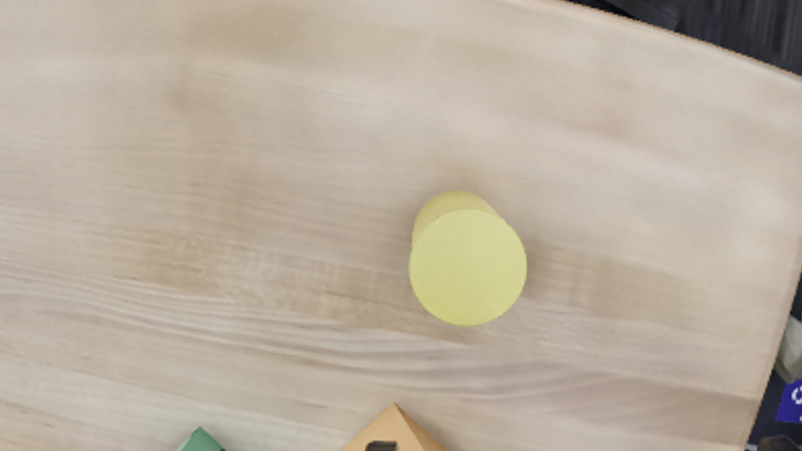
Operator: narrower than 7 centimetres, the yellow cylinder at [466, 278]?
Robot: Yes
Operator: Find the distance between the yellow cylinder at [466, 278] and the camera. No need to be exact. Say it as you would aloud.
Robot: Twenty-two centimetres
